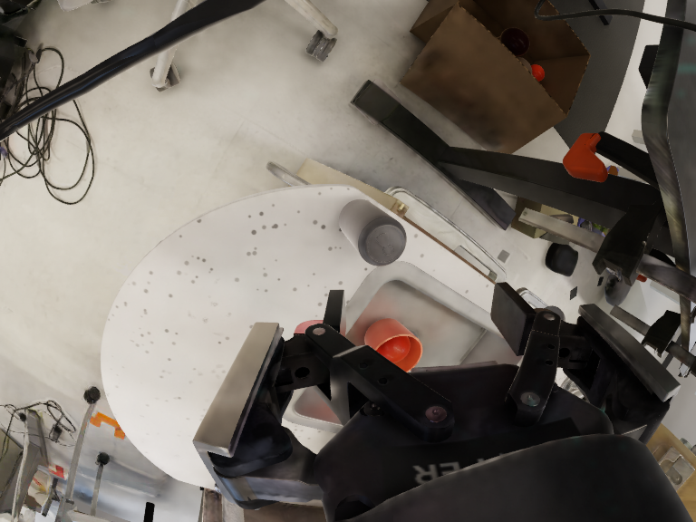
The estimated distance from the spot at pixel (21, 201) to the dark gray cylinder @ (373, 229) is 100.9 cm.
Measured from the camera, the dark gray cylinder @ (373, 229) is 16.0 cm away.
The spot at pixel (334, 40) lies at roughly 57.6 cm from the camera.
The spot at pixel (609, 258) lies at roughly 20.9 cm from the camera.
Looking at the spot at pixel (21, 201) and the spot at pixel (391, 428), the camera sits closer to the spot at pixel (391, 428).
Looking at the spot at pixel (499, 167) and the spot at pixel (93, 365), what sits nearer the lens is the spot at pixel (499, 167).
